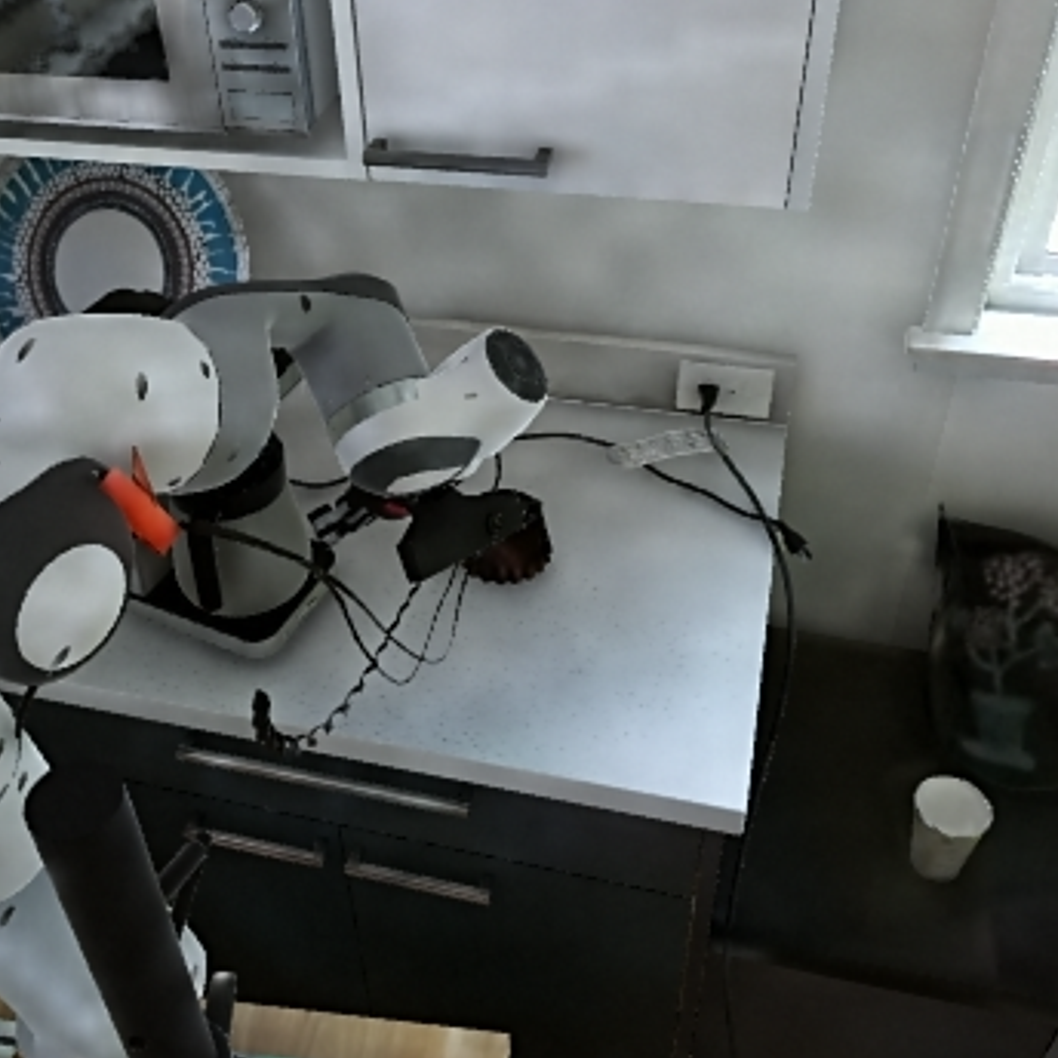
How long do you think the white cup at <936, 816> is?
0.4 feet
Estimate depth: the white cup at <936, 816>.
5.1 feet
